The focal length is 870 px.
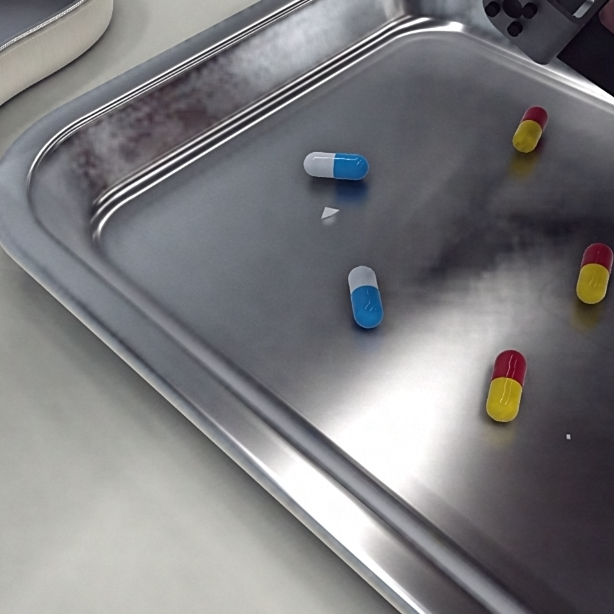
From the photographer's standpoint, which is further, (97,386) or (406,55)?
(406,55)

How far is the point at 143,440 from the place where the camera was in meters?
0.208

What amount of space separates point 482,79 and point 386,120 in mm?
40

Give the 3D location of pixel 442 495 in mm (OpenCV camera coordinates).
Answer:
(30, 42, 194)

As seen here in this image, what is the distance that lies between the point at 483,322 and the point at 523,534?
0.196 ft

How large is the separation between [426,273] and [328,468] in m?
0.082

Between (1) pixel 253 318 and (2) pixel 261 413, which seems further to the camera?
(1) pixel 253 318

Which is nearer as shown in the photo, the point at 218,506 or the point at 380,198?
the point at 218,506

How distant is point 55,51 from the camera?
1.007 feet

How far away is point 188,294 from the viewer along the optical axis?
239mm

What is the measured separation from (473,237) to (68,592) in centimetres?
14.1

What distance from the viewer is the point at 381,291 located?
9.29 inches

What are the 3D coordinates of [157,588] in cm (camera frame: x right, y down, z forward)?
(-3.1, 5.9, 18.3)

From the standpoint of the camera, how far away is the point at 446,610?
0.153m

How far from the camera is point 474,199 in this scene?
25.9 cm

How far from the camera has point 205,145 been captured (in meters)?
0.280

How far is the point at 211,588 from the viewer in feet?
0.600
